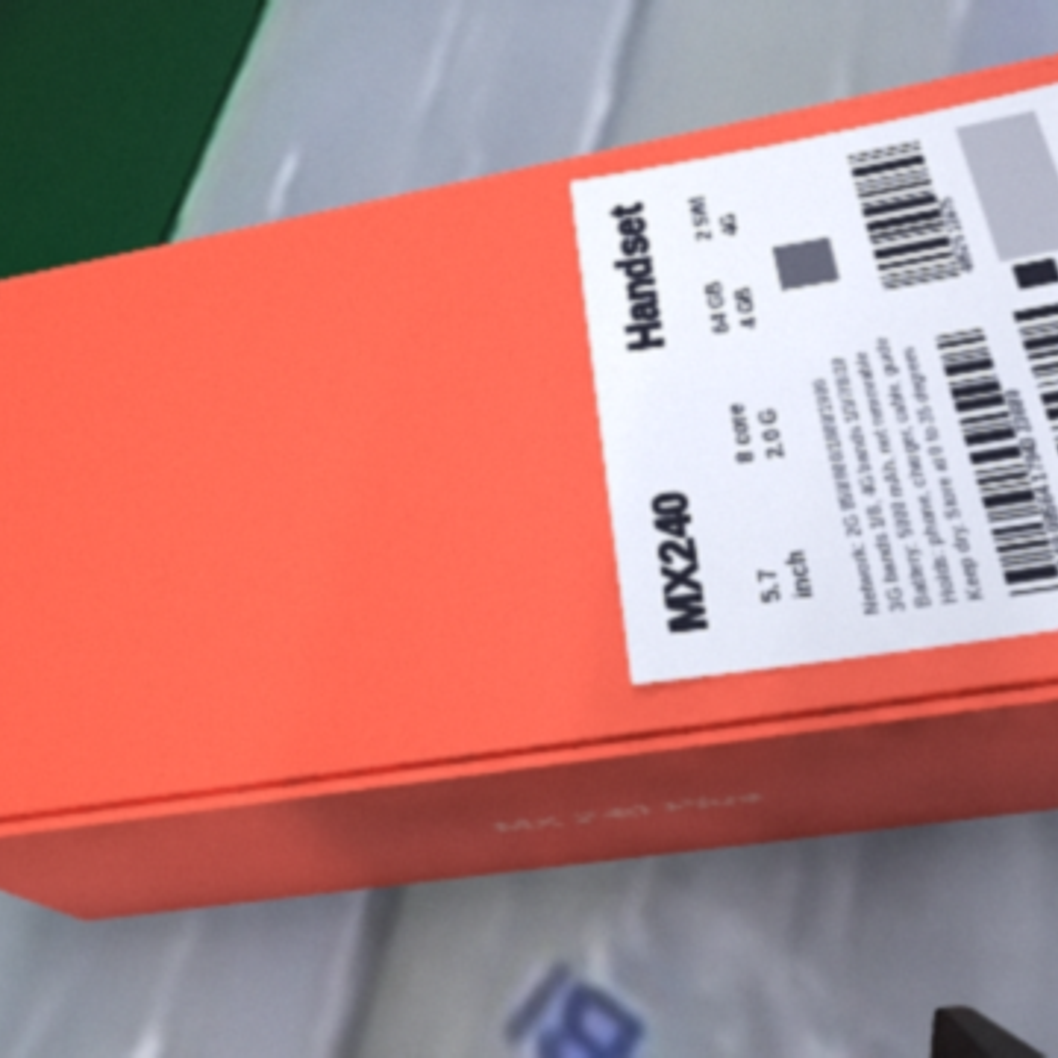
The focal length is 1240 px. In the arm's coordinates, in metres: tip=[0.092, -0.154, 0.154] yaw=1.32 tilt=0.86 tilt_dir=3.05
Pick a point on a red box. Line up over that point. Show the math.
Red box: at (492, 836)
Spot straight below the gripper: below the image
Error right in the image ≈ -0.012 m
Error up in the image ≈ 0.035 m
Image right, in the arm's axes = (cos(yaw), sin(yaw)) = (cos(1.32), sin(1.32)) = (0.248, 0.969)
Image up, in the arm's axes = (-sin(yaw), cos(yaw)) = (-0.969, 0.248)
Move = error right · image right + error up · image up = -0.012 · (0.248, 0.969) + 0.035 · (-0.969, 0.248) = (-0.037, -0.003) m
New position = tip + move = (0.092, -0.154) + (-0.037, -0.003) = (0.055, -0.157) m
Length of the move = √((-0.037)² + (-0.003)²) = 0.037 m
Lined up before the move (within 0.02 m)? 0.037 ≥ 0.02, so no
